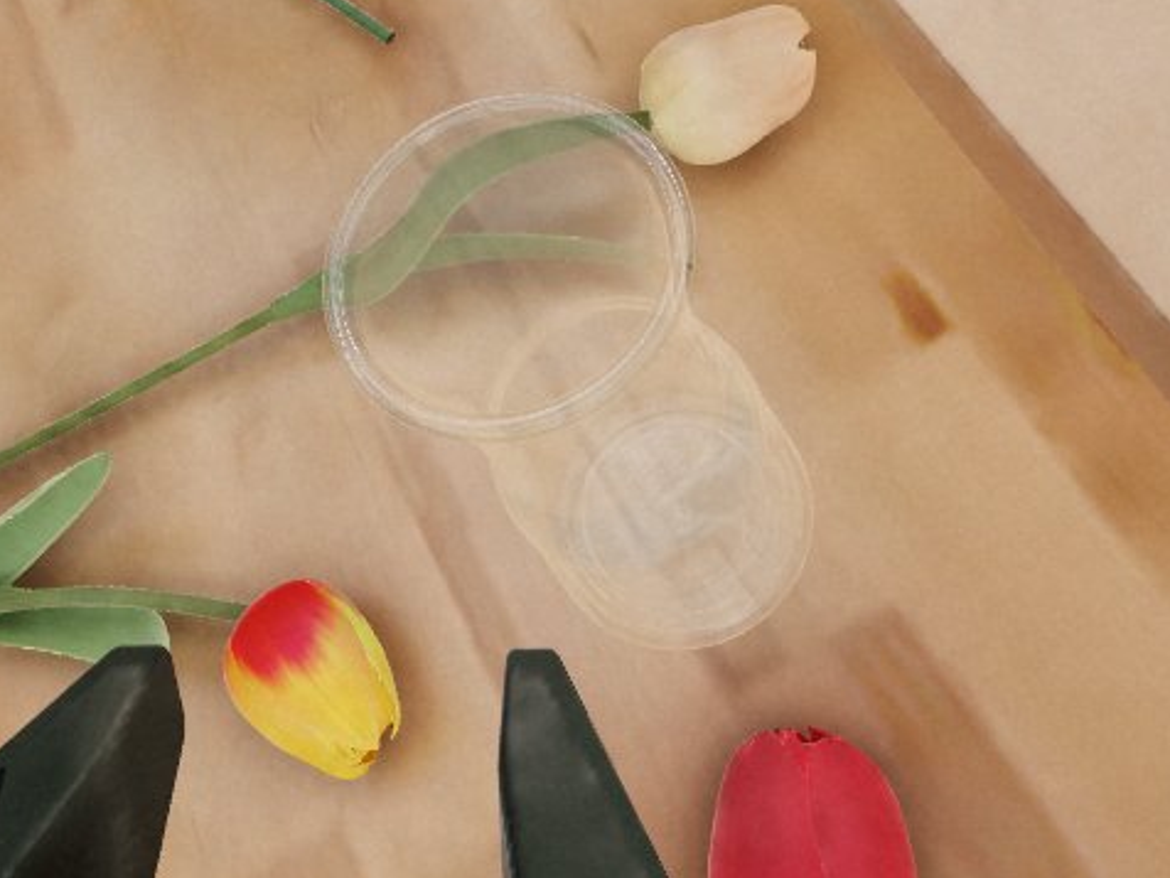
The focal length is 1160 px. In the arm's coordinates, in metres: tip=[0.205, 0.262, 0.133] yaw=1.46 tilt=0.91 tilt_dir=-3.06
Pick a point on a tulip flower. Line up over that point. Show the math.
Tulip flower: at (777, 832)
Where the gripper would land: (662, 761)
Offset right in the picture ≈ 0.026 m
Offset up in the picture ≈ -0.012 m
Picture right, in the arm's axes = (cos(yaw), sin(yaw)) = (cos(1.46), sin(1.46)) = (0.111, 0.994)
Picture up, in the arm's axes = (-sin(yaw), cos(yaw)) = (-0.994, 0.111)
Move = offset right * picture right + offset up * picture up = 0.026 * (0.111, 0.994) + (-0.012) * (-0.994, 0.111) = (0.015, 0.025) m
New position = tip + move = (0.205, 0.262) + (0.015, 0.025) = (0.220, 0.287) m
Length of the move = sqrt(0.015^2 + 0.025^2) = 0.029 m
Lined up to begin with (within 0.02 m)? 0.029 >= 0.02, so no
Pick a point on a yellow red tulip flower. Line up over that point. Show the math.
Yellow red tulip flower: at (330, 724)
Where the gripper would land: (662, 761)
Offset right in the picture ≈ -0.064 m
Offset up in the picture ≈ 0.007 m
Picture right, in the arm's axes = (cos(yaw), sin(yaw)) = (cos(1.46), sin(1.46)) = (0.111, 0.994)
Picture up, in the arm's axes = (-sin(yaw), cos(yaw)) = (-0.994, 0.111)
Move = offset right * picture right + offset up * picture up = -0.064 * (0.111, 0.994) + 0.007 * (-0.994, 0.111) = (-0.014, -0.063) m
New position = tip + move = (0.205, 0.262) + (-0.014, -0.063) = (0.191, 0.199) m
Length of the move = sqrt((-0.014)^2 + (-0.063)^2) = 0.065 m
Lined up to begin with (within 0.02 m)? 0.065 >= 0.02, so no
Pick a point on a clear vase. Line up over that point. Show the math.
Clear vase: at (505, 301)
Where the gripper would land: (662, 761)
Offset right in the picture ≈ -0.006 m
Offset up in the picture ≈ 0.065 m
Picture right, in the arm's axes = (cos(yaw), sin(yaw)) = (cos(1.46), sin(1.46)) = (0.111, 0.994)
Picture up, in the arm's axes = (-sin(yaw), cos(yaw)) = (-0.994, 0.111)
Move = offset right * picture right + offset up * picture up = -0.006 * (0.111, 0.994) + 0.065 * (-0.994, 0.111) = (-0.065, 0.001) m
New position = tip + move = (0.205, 0.262) + (-0.065, 0.001) = (0.140, 0.263) m
Length of the move = sqrt((-0.065)^2 + 0.001^2) = 0.065 m
Lined up to begin with (within 0.02 m)? 0.065 >= 0.02, so no
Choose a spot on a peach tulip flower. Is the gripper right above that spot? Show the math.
Peach tulip flower: at (684, 99)
Where the gripper would land: (662, 761)
Offset right in the picture ≈ 0.014 m
Offset up in the picture ≈ 0.143 m
Picture right, in the arm's axes = (cos(yaw), sin(yaw)) = (cos(1.46), sin(1.46)) = (0.111, 0.994)
Picture up, in the arm's axes = (-sin(yaw), cos(yaw)) = (-0.994, 0.111)
Move = offset right * picture right + offset up * picture up = 0.014 * (0.111, 0.994) + 0.143 * (-0.994, 0.111) = (-0.141, 0.030) m
New position = tip + move = (0.205, 0.262) + (-0.141, 0.030) = (0.064, 0.292) m
Length of the move = sqrt((-0.141)^2 + 0.030^2) = 0.144 m
Lined up (within 0.02 m)? 0.144 >= 0.02, so no
